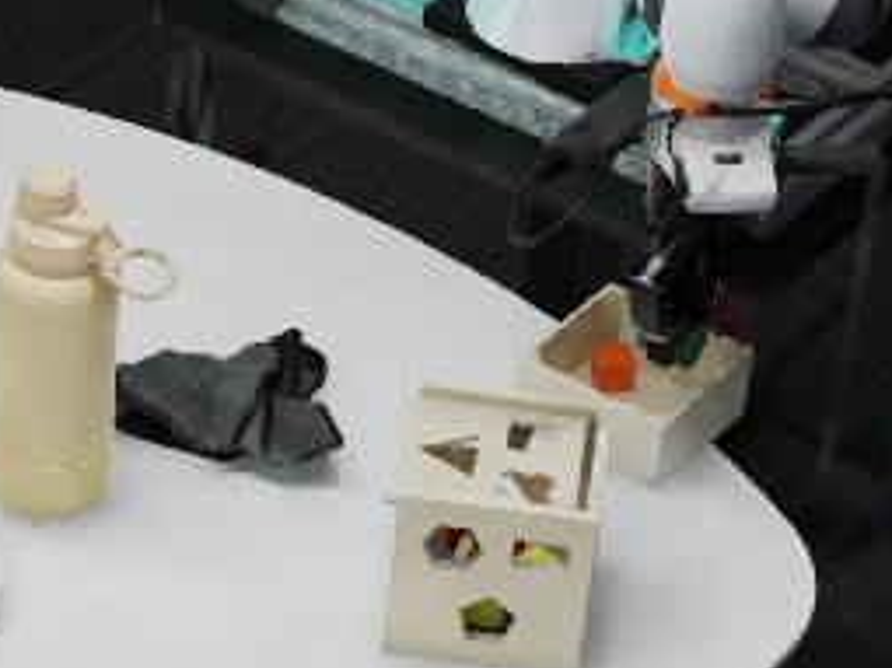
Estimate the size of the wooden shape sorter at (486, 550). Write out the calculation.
Actual span ≈ 19.7 cm
Endpoints: (470, 664), (509, 389)
Span in pixels = √((509 − 470)² + (664 − 389)²) = 278 px
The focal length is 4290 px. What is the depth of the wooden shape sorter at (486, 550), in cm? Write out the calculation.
Distance = focal length × actual span / span in pixels = 4290 × 19.7 / 278 = 304.0 cm
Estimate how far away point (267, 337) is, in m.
3.304
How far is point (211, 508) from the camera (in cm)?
312.5
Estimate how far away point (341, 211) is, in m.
3.455
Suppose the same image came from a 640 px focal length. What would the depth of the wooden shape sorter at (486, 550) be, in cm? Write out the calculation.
Distance = focal length × actual span / span in pixels = 640 × 19.7 / 278 = 45.4 cm
